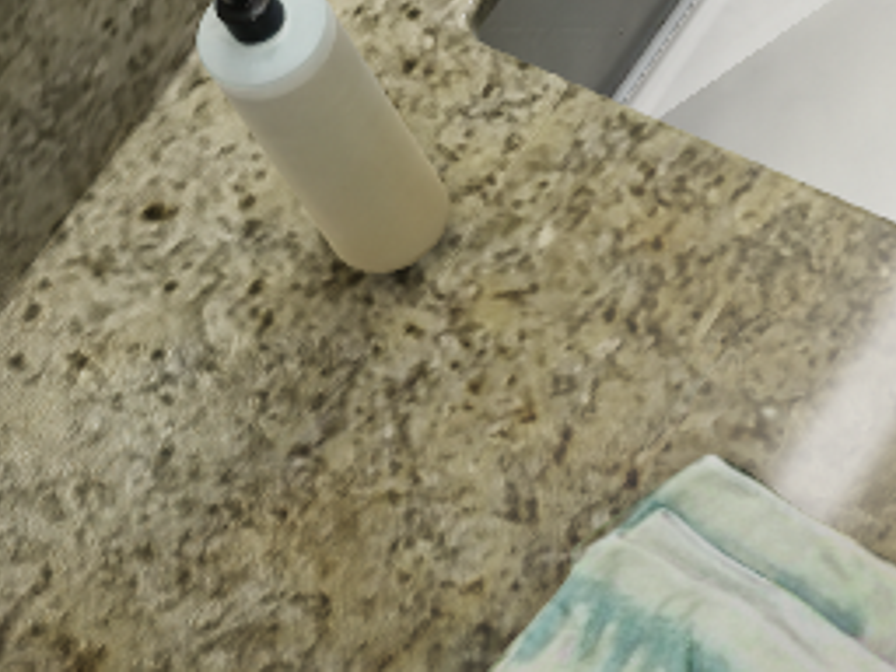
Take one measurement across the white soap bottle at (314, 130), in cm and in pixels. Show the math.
True size ≈ 6.0 cm
Opposite edges: (271, 160), (380, 87)
Size in the image = √((380 - 271)² + (160 - 87)²) = 131 px
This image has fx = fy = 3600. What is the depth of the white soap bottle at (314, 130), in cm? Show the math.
Depth = focal length · true size / size in the image = 3600 · 6.0 / 131 = 164.9 cm
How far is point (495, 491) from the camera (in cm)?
165.0
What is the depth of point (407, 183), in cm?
168.6
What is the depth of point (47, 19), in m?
1.722
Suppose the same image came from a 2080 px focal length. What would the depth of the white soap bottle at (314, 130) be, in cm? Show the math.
Depth = focal length · true size / size in the image = 2080 · 6.0 / 131 = 95.3 cm
